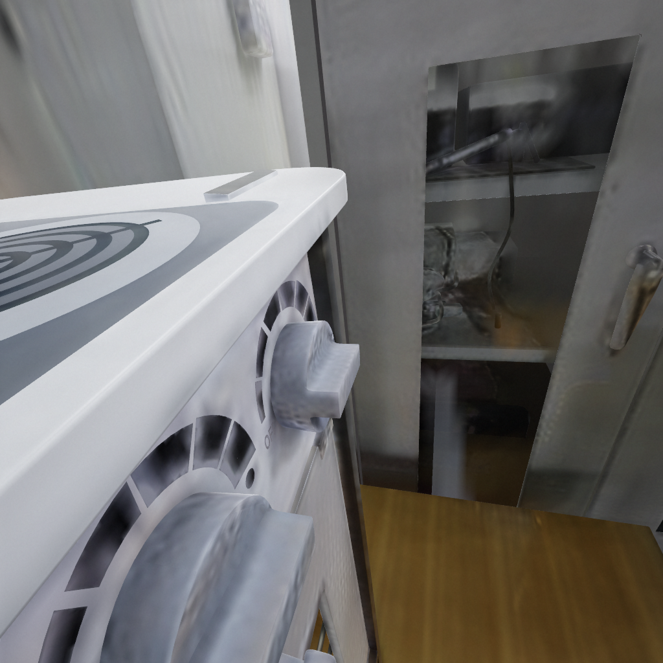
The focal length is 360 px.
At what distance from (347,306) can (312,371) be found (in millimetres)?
436

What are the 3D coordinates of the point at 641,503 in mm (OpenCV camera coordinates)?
(549, 305, 630)

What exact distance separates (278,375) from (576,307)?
0.503 meters

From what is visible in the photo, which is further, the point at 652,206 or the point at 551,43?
the point at 652,206

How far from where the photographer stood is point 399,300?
1.722ft

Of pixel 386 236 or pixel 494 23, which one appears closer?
pixel 494 23

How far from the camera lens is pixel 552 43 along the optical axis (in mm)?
347

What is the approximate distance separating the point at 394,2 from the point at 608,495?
31.88 inches

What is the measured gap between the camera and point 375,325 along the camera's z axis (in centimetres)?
55.5

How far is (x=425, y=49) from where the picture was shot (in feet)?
1.213

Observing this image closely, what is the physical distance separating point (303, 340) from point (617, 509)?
82.2cm

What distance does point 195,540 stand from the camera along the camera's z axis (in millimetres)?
60

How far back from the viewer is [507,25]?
347 millimetres

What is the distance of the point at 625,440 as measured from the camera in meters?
0.568

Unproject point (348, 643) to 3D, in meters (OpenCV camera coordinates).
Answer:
(0.012, 0.222, 0.254)

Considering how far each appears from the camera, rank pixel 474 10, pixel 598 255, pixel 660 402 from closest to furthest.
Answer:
pixel 474 10, pixel 598 255, pixel 660 402

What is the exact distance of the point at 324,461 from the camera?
18.2cm
